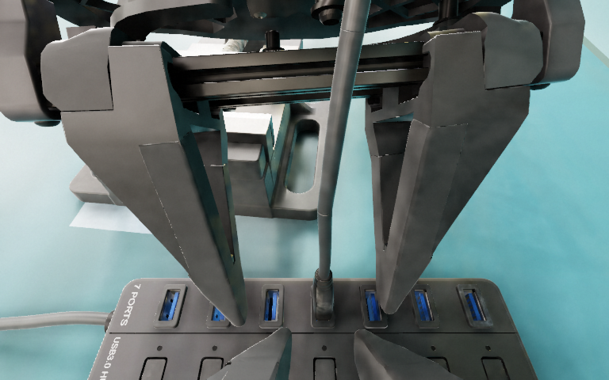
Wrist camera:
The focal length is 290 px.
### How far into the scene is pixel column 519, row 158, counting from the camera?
About 21 centimetres

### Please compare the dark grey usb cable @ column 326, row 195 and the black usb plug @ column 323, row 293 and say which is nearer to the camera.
The dark grey usb cable

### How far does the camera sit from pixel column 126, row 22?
About 7 centimetres

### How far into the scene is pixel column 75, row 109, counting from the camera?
About 6 centimetres

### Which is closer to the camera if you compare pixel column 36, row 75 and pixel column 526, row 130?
Pixel column 36, row 75

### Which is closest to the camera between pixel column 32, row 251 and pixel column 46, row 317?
Pixel column 46, row 317

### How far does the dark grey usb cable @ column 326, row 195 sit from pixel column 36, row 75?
About 8 centimetres

